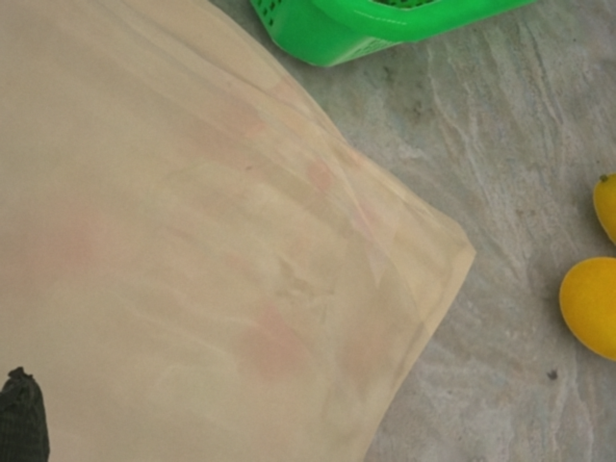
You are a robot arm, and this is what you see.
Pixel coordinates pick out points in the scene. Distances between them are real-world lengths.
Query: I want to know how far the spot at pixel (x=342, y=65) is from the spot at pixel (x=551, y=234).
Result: Estimated: 20.0 centimeters.
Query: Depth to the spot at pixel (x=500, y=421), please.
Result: Roughly 40.3 centimeters from the viewpoint.
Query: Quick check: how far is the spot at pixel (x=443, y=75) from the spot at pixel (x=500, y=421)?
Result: It's about 25.0 centimeters.
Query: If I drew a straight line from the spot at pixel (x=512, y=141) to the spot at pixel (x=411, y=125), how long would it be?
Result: Close to 9.2 centimeters.
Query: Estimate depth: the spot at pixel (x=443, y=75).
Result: The depth is 47.7 centimeters.
